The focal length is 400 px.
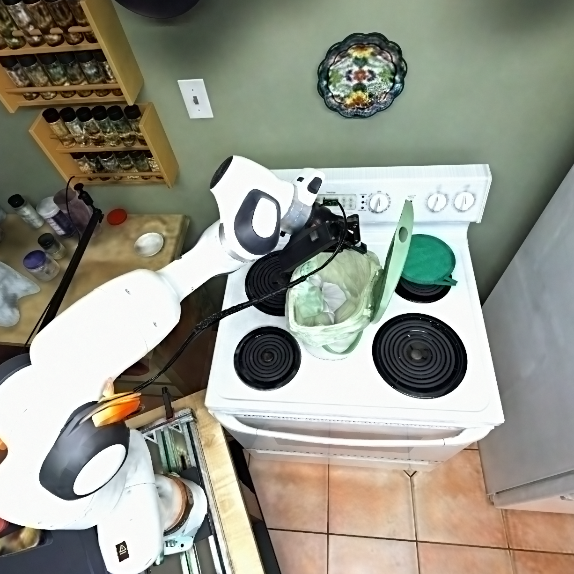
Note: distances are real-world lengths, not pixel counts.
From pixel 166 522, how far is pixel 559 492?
1.06m

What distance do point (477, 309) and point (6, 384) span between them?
1.09 meters

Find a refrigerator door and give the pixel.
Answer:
(565,496)

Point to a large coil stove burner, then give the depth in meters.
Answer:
(417,353), 1.071 meters

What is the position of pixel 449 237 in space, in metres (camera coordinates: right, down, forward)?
(0.520, -0.159, 1.270)

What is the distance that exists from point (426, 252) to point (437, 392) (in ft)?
1.43

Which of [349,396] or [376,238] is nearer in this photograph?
[349,396]

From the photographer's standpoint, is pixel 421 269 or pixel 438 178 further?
pixel 421 269

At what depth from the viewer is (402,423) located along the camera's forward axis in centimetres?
104.3

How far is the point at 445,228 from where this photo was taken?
126.6 cm

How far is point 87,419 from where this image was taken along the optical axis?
1.511 feet

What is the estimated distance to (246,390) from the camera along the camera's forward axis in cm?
107.5

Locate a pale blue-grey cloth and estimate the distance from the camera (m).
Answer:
(4, 301), 1.312 m

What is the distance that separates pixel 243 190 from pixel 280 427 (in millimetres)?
800

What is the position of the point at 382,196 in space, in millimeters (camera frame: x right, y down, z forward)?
(270, -256, 1122)

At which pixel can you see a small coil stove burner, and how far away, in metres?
[440, 288], 1.167 metres

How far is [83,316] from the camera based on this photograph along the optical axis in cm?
47.1

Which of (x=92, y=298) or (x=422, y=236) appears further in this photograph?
(x=422, y=236)

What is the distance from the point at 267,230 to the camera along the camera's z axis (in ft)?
2.12

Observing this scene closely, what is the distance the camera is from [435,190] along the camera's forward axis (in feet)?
3.62

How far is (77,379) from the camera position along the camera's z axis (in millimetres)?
458
